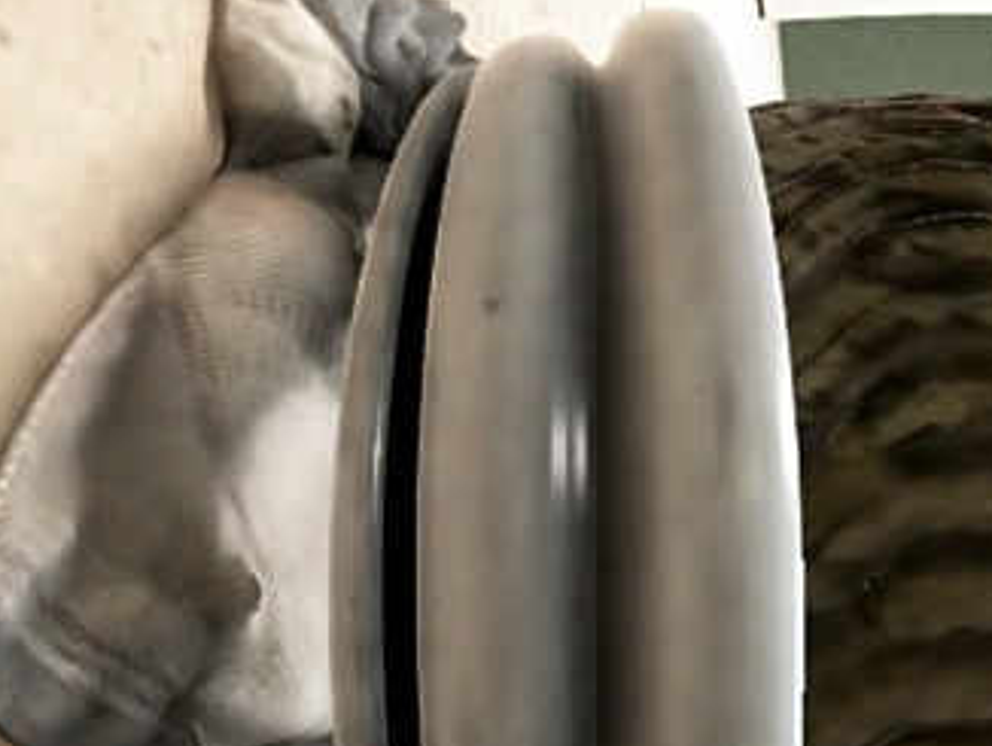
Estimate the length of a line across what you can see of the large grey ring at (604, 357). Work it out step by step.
True size ≈ 6.6 cm
Edges: (328, 615), (800, 615)
Apparent size = 800 − 328 = 472 px
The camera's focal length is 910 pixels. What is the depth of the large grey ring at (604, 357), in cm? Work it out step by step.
Depth = focal length × true size ÷ apparent size = 910 × 6.6 ÷ 472 = 12.7 cm
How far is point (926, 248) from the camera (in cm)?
49.7
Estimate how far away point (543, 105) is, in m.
0.156
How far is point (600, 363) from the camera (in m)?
0.136
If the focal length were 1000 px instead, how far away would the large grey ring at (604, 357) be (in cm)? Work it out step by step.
Depth = focal length × true size ÷ apparent size = 1000 × 6.6 ÷ 472 = 14.0 cm
